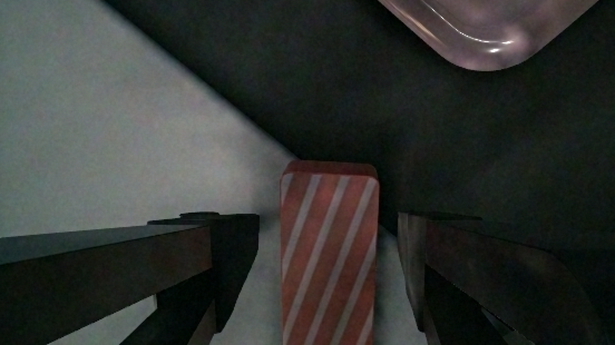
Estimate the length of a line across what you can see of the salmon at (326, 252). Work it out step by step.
True size ≈ 2.4 cm
Edges: (280, 252), (376, 252)
Apparent size = 376 − 280 = 96 px
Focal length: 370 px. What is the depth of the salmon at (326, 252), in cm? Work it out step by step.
Depth = focal length × true size ÷ apparent size = 370 × 2.4 ÷ 96 = 9.2 cm
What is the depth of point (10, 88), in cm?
9.8
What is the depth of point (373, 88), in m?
0.11
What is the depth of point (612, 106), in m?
0.11
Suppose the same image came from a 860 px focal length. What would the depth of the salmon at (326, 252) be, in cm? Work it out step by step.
Depth = focal length × true size ÷ apparent size = 860 × 2.4 ÷ 96 = 21.5 cm
